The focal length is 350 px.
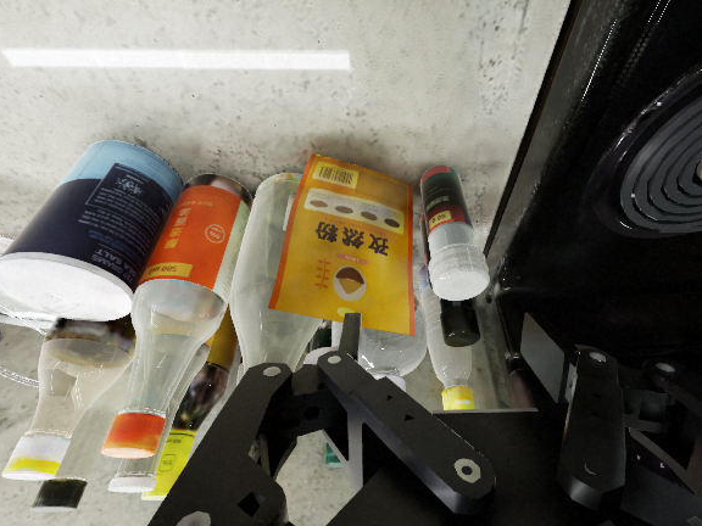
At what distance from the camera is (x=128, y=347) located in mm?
348

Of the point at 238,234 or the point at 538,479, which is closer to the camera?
the point at 538,479

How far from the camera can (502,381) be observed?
1.543ft

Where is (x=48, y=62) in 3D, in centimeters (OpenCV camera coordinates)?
(-22.7, -15.3, 30.3)

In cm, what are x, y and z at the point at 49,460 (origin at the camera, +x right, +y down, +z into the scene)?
(-21.8, 14.6, 29.2)

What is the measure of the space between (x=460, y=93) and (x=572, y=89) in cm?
8.9

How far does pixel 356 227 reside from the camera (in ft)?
1.047

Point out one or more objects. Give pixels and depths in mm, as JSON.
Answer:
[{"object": "sauce bottle", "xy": [189, 294], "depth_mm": 293}, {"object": "small spice jar", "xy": [453, 223], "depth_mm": 301}, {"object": "yellow food packet", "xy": [354, 245], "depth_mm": 309}]

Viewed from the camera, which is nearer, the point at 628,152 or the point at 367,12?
the point at 367,12

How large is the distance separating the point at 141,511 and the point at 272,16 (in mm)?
519

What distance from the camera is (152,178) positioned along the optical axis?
34.9 centimetres

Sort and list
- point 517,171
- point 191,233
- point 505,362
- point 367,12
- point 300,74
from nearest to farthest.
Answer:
point 367,12 < point 300,74 < point 191,233 < point 517,171 < point 505,362

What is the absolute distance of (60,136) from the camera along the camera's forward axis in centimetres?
35.5

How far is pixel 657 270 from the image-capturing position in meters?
0.384

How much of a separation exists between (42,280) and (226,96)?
0.639ft

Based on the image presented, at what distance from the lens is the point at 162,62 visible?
29.6 centimetres

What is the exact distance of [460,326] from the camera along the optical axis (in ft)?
1.007

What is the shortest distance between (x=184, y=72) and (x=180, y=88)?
15 millimetres
